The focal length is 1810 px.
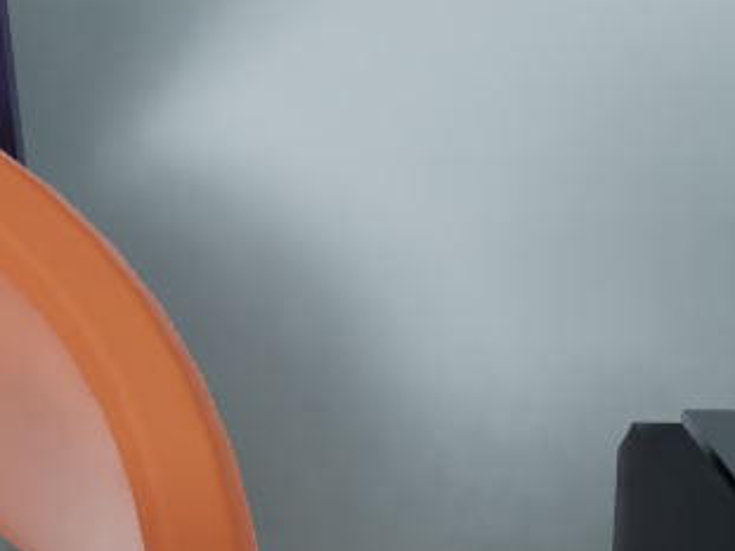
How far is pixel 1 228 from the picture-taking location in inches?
3.92

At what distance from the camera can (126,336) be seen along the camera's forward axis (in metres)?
0.10

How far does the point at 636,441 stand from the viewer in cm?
7.5

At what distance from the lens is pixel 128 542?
10.3 centimetres

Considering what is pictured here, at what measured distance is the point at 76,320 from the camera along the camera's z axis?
9.7cm

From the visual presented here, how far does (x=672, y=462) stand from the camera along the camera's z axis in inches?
2.83

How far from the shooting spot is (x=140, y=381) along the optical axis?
95 mm

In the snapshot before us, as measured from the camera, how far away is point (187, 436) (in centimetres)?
9.4
